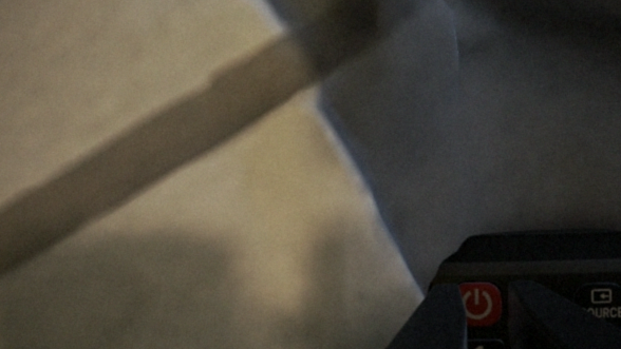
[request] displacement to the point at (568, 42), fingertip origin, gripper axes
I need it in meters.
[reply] right by 0.021 metres / up by 0.042 metres / forward by 0.039 metres
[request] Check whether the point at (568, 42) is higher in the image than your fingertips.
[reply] yes
